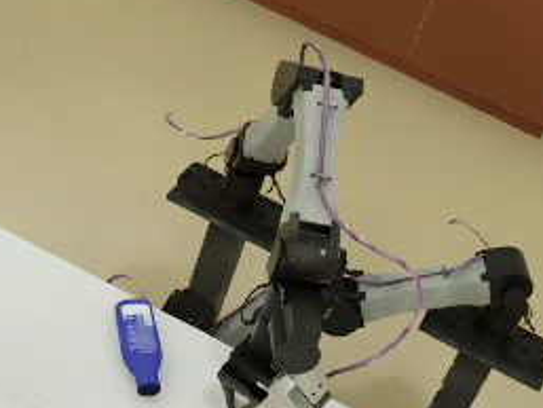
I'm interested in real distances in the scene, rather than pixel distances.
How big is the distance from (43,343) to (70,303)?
0.288 feet

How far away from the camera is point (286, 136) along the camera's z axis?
1487 millimetres

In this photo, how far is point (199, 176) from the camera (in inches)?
67.80

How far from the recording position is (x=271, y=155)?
5.134 feet

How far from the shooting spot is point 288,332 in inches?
47.89

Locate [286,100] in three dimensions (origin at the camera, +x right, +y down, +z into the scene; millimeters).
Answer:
(19, -135, 1356)

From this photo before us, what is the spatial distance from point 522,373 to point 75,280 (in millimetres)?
696

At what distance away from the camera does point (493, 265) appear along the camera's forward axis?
5.073 feet

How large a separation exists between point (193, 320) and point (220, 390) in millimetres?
197

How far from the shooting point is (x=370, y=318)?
1.574 m

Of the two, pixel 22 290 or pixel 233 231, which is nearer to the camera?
pixel 22 290

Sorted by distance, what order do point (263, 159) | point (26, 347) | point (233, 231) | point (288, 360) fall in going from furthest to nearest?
point (233, 231) → point (263, 159) → point (26, 347) → point (288, 360)

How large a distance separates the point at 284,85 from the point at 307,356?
1.156ft

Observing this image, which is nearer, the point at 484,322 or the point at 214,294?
the point at 484,322

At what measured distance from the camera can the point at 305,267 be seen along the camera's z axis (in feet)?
4.060

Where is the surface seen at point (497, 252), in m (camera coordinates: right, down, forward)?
(0.344, 0.074, 1.567)

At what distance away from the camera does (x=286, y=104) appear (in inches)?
54.00

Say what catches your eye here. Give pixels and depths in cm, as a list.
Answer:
- blue bottle (138, 356): 137.2 cm
